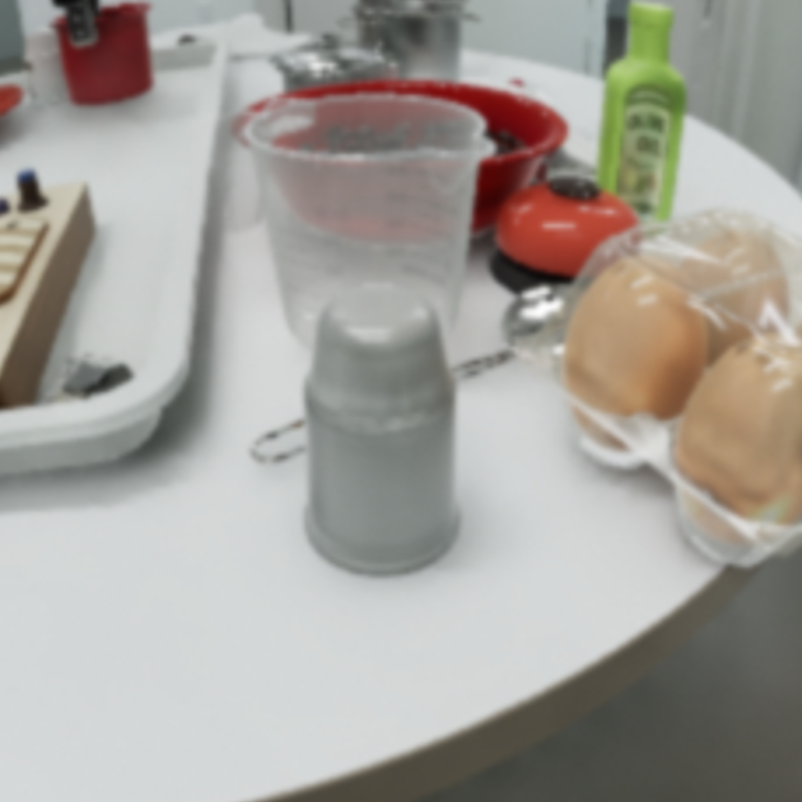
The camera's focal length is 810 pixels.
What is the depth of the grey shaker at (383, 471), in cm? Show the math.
Actual size ≈ 7.7 cm
Endpoints: (383, 283), (383, 576)
Apparent size = 576 − 283 = 293 px
Depth = focal length × actual size / apparent size = 810 × 7.7 / 293 = 21.3 cm
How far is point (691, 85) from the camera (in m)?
1.51
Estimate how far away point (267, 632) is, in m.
0.21
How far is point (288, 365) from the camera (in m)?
0.30
